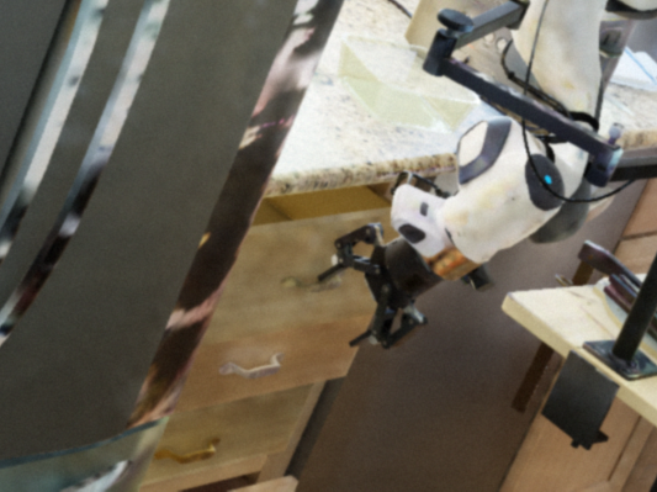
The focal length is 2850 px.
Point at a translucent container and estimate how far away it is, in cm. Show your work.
Pixel: (398, 78)
Endpoints: (337, 73), (480, 99)
Size in the image = √((480 − 337)² + (99 − 73)²) = 145 px
True size ≈ 19.3 cm
Depth = focal length × true size ÷ size in the image = 2850 × 19.3 ÷ 145 = 379.3 cm
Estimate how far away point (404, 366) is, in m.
4.031
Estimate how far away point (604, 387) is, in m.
3.420
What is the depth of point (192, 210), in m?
3.060
